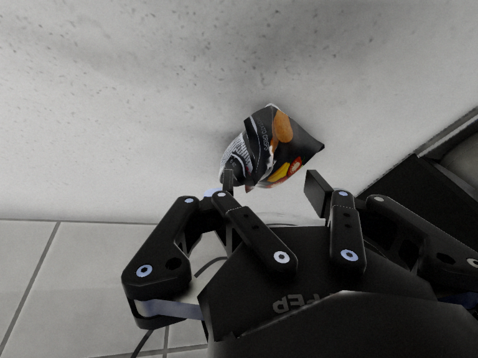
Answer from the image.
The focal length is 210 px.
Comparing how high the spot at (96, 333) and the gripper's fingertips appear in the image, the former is lower.
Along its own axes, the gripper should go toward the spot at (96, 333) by 22.8 centimetres to the left and 25.5 centimetres down.
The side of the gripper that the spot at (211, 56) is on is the left.
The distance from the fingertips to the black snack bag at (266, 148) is 3.3 centimetres.
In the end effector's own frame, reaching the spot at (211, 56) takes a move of 4.7 centimetres to the left, 9.1 centimetres up and 5.6 centimetres forward.
